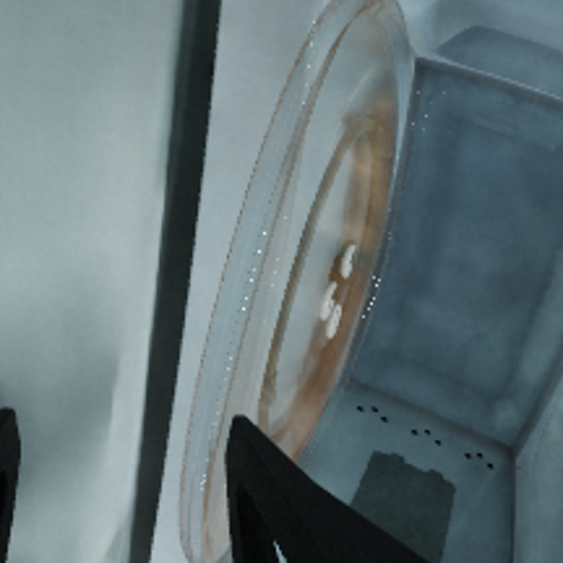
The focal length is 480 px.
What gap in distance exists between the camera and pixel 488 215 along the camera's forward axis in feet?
1.21

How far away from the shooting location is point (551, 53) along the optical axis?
0.26 m

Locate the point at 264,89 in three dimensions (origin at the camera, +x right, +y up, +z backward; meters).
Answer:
(-0.002, 0.053, -0.129)

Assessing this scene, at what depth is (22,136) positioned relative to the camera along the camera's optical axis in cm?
10.0

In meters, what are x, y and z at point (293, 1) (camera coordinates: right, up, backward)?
(0.008, 0.076, -0.118)

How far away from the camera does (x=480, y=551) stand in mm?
275

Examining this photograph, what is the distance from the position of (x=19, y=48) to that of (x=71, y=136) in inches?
1.18

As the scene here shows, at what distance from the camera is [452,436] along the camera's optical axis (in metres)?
0.39

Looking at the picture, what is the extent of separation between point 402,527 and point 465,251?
0.712 ft

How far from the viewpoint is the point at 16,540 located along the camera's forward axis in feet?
0.45

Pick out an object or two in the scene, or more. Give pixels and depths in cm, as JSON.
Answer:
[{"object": "turntable plate", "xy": [274, 311], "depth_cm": 13.1}]

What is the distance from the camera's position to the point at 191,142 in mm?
174

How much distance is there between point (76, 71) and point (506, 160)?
13.25 inches

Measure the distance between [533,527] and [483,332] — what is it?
0.553ft

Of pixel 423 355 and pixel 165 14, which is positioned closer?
pixel 165 14

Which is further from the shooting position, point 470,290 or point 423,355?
point 423,355

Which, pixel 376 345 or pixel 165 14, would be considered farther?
pixel 376 345

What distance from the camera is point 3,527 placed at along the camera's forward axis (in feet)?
0.26
